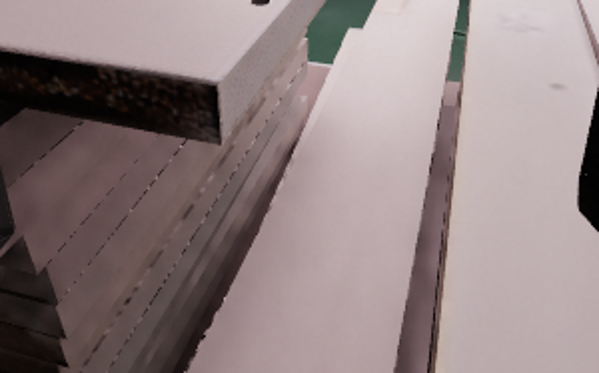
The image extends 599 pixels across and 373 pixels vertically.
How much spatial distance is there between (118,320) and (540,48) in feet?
0.975

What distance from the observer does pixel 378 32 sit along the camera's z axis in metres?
0.502

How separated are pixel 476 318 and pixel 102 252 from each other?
0.138 m

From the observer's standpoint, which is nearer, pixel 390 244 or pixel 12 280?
pixel 12 280

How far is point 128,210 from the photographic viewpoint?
0.231 m

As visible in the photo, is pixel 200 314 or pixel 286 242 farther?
pixel 200 314

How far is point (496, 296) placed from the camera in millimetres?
202

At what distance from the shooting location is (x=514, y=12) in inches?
15.90

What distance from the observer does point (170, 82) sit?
137 mm

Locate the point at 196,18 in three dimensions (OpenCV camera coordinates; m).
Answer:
(-0.031, -0.051, 0.165)

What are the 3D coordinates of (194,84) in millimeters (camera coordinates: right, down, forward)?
(-26, -25, 135)

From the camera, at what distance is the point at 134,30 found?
6.22 inches

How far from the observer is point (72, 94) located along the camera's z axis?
149 mm

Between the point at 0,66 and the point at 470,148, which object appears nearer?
the point at 0,66

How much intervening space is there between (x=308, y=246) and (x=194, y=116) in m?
0.163

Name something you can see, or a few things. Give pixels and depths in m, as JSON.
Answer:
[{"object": "long white board", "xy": [296, 292], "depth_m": 0.271}]

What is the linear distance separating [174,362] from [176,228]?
89 mm

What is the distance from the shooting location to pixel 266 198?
460 mm
